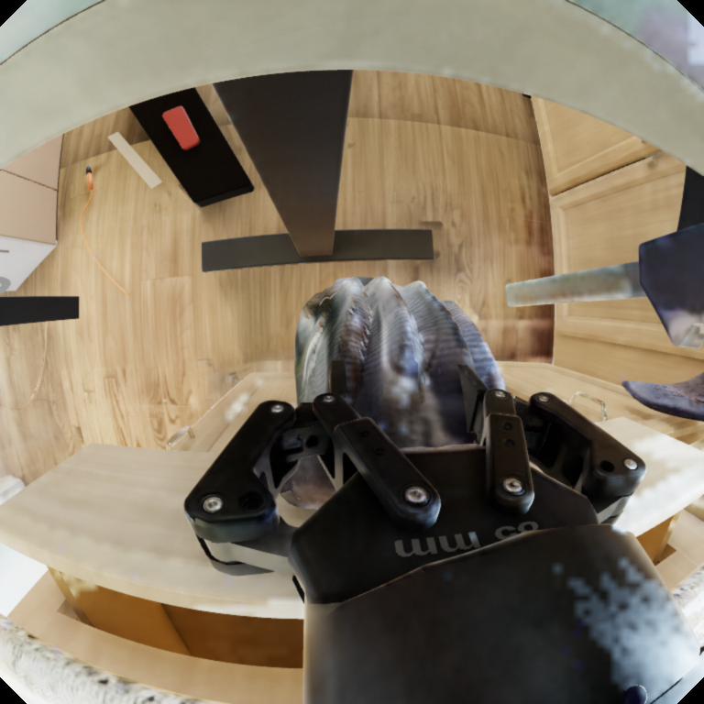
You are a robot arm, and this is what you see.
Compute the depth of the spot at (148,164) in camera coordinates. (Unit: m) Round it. 0.81 metres
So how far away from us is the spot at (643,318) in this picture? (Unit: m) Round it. 0.52 metres
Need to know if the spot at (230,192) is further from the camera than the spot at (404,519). yes
